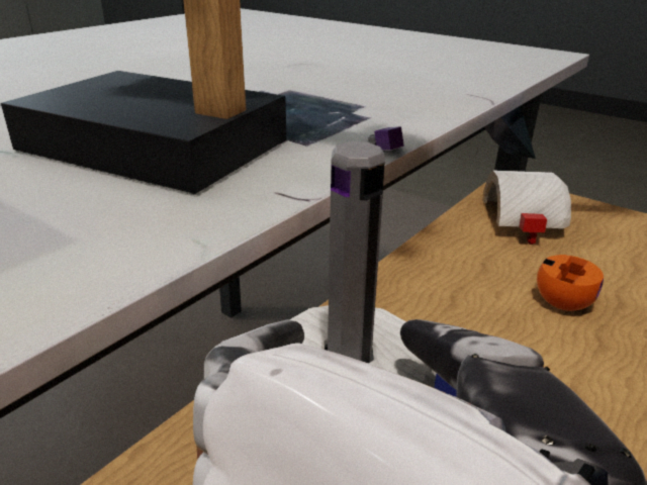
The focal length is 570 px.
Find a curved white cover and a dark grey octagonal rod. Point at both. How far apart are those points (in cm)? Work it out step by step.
Curved white cover: at (536, 200), depth ≈ 53.1 cm
Dark grey octagonal rod: at (349, 332), depth ≈ 21.9 cm
Difference in the image plane ≈ 20.2 cm
Depth difference = 53.1 − 21.9 = 31.2 cm
Distance = √(difference in the image plane² + depth difference²) = √(20.2² + 31.2²) = 37.2 cm
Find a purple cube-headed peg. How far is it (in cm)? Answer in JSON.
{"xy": [392, 135], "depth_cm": 47.4}
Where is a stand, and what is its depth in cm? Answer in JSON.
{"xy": [121, 115], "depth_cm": 43.1}
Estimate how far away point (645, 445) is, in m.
0.329
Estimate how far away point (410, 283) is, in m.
0.472
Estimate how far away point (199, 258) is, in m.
0.332
